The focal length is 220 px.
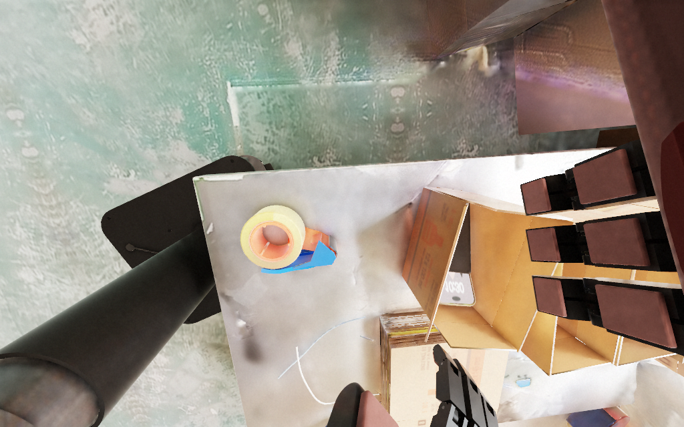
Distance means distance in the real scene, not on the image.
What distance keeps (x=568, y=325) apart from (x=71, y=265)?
6.793ft

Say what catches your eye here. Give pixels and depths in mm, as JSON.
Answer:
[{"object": "tape dispenser", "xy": [271, 257], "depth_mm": 420}]

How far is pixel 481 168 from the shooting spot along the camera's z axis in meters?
0.466

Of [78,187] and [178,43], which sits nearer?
[178,43]

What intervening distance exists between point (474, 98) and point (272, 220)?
127.3cm

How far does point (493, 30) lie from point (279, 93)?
3.095ft

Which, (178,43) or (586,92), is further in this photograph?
(178,43)

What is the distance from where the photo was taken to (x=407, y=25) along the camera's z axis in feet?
3.453

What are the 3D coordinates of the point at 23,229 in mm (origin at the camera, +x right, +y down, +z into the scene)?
(-1650, 81, 1163)

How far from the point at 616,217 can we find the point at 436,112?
1223 millimetres

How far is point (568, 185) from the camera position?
0.153 metres

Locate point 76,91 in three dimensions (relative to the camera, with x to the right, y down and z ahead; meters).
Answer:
(-1.223, -0.564, 1.036)

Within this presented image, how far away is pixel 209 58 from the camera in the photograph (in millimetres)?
1020

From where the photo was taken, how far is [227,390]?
1.522 meters

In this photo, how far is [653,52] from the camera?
0.010m

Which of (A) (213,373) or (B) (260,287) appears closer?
(B) (260,287)

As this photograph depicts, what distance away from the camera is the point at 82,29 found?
3.197 feet

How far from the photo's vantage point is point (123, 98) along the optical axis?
1049 mm
